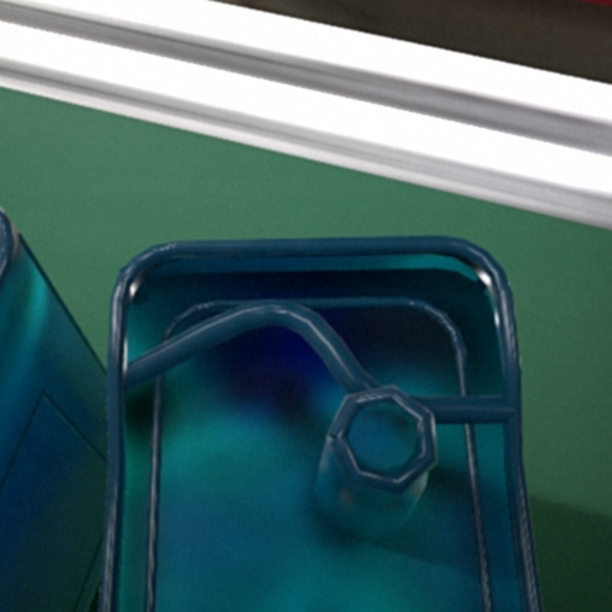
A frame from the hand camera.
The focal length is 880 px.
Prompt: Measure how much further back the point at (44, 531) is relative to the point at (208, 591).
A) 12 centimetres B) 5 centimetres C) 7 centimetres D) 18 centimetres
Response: B

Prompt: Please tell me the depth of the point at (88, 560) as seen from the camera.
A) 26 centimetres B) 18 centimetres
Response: B

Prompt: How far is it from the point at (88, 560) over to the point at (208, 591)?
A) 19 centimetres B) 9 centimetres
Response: B

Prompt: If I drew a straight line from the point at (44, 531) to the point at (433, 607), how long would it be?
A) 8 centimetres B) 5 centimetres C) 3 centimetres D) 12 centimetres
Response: A

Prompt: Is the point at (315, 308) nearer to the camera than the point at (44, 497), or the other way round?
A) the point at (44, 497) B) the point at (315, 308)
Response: B

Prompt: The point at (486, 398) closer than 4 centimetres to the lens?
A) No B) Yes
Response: A

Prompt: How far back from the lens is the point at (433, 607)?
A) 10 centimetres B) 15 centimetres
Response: A

